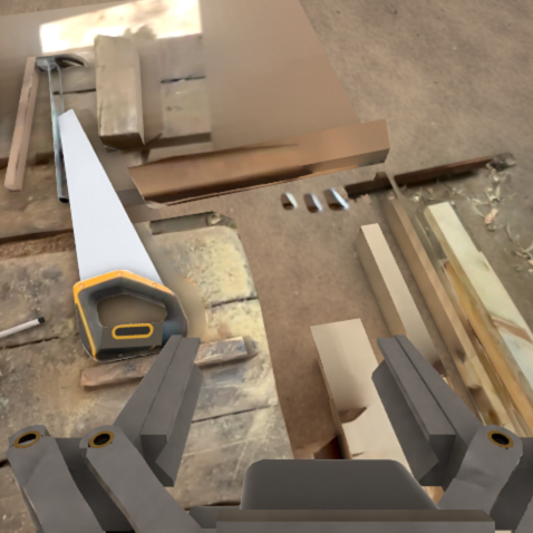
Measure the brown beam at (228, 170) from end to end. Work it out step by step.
Actual size ≈ 45.2 cm
Opposite edges: (138, 188), (389, 140)
Apparent size = sqrt((389 - 138)^2 + (188 - 140)^2) = 256 px
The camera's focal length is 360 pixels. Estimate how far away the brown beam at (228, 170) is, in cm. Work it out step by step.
Distance from the camera = focal length * actual size / apparent size = 360 * 45.2 / 256 = 63.6 cm
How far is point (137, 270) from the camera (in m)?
0.534
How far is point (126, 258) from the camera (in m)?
0.544
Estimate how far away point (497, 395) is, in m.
1.354
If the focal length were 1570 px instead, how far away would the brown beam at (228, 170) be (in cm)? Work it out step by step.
Distance from the camera = focal length * actual size / apparent size = 1570 * 45.2 / 256 = 277.2 cm
